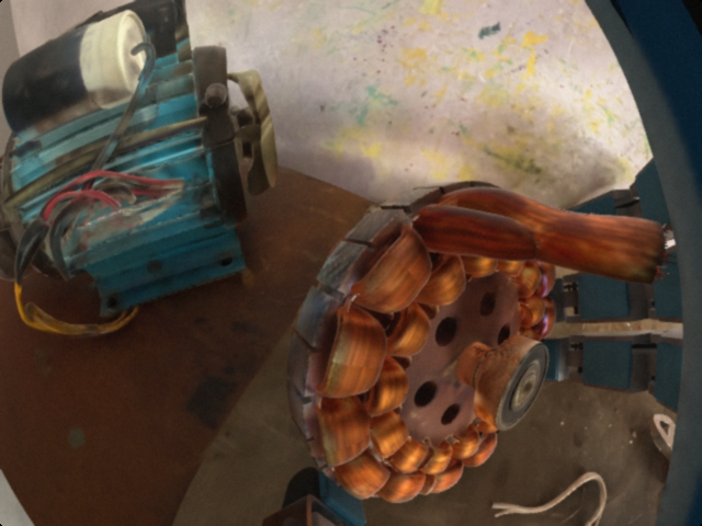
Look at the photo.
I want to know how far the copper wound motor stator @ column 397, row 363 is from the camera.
8.4 centimetres

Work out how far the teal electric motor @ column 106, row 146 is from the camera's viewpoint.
9.1 centimetres

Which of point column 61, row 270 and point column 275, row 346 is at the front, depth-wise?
point column 61, row 270

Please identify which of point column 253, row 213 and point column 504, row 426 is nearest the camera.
point column 504, row 426

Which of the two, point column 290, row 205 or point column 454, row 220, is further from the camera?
point column 290, row 205

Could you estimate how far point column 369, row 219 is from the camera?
8.4 centimetres

